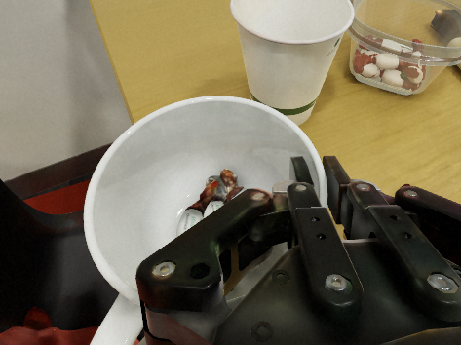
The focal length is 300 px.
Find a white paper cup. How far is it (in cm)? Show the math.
Pixel: (299, 56)
Edges: (234, 19), (331, 63)
Span in the image = √((331 - 234)² + (63 - 19)²) = 107 px
True span ≈ 7.9 cm
Distance from the camera = focal length · true span / span in the image = 300 · 7.9 / 107 = 22.1 cm
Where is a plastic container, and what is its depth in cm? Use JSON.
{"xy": [429, 17], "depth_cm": 32.5}
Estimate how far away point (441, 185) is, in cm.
25.7
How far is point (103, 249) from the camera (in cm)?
13.6
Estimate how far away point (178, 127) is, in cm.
19.4
